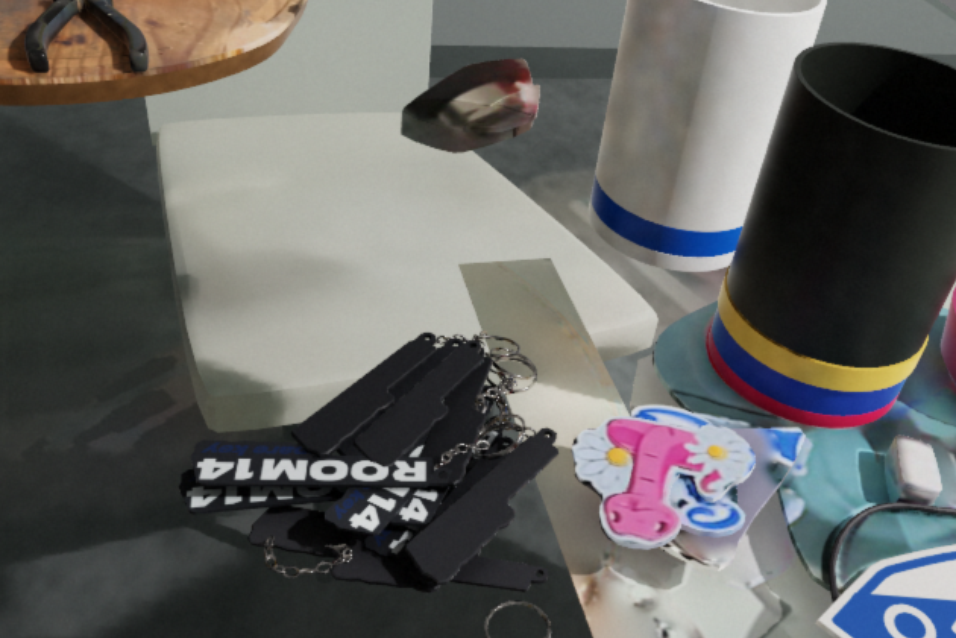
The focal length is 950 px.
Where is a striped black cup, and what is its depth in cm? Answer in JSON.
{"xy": [849, 207], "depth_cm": 39.3}
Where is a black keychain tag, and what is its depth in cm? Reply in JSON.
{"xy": [448, 538], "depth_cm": 36.0}
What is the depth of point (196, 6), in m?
0.660
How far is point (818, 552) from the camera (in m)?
0.406
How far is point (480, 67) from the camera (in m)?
0.676
